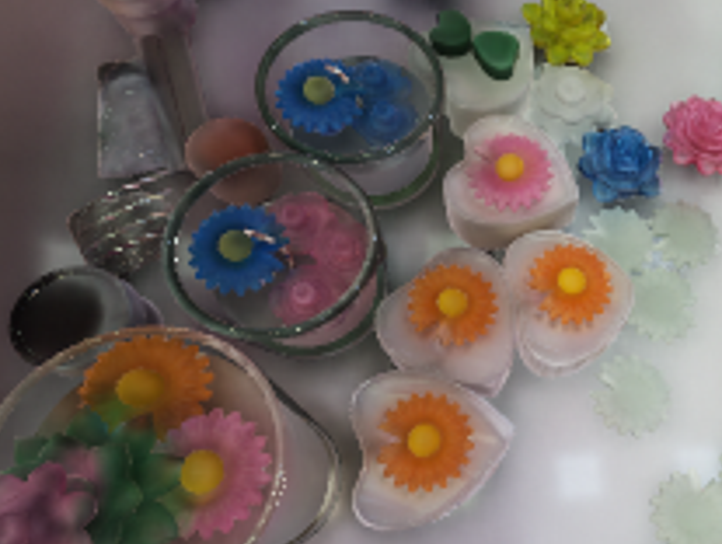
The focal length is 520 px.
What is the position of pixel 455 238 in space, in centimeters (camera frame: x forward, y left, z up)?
(19.3, -3.8, 1.0)

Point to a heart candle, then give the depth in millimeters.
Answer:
(437, 430), 144 millimeters

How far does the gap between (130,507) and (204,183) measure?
9.5 cm

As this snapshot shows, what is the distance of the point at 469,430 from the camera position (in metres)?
0.143

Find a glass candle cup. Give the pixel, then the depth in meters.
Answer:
(134, 507), 0.108 meters

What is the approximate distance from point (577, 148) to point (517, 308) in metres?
0.081

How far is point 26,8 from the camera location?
0.277m

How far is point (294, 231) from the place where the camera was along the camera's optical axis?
0.578ft

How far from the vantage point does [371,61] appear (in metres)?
0.201

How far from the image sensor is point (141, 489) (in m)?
0.113

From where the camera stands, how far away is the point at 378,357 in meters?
0.181

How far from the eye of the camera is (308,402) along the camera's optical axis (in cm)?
18.0

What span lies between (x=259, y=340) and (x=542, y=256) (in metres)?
0.087

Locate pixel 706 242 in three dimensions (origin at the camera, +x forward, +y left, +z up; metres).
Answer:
(0.164, -0.126, 0.012)

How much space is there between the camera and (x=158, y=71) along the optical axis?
245 millimetres

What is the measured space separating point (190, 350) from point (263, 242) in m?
0.049
